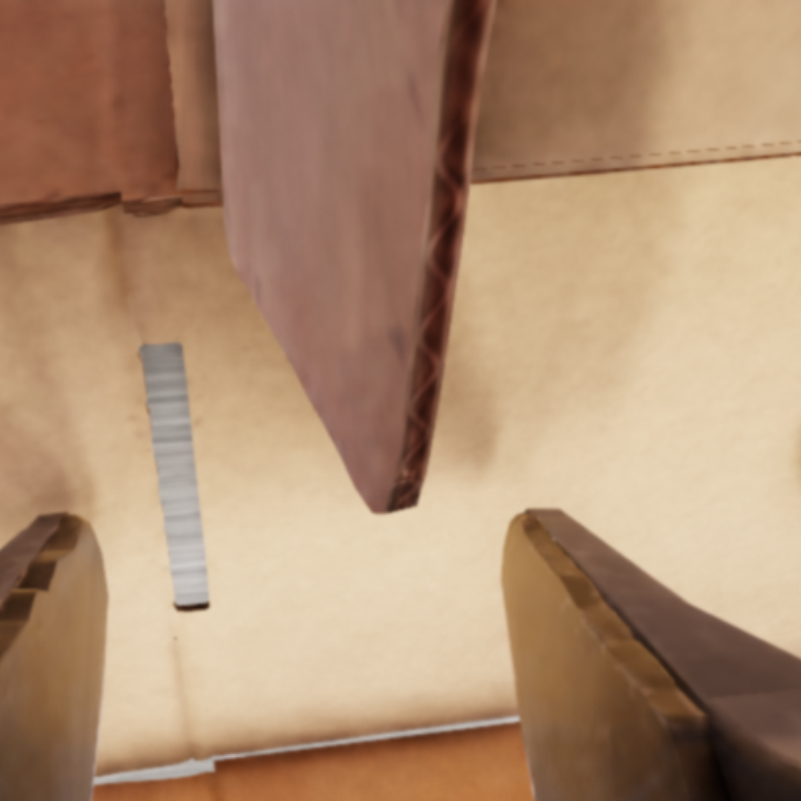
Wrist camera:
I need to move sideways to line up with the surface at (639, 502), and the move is four centimetres to the right.
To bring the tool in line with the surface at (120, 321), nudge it left.
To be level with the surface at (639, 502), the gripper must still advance one centimetre.
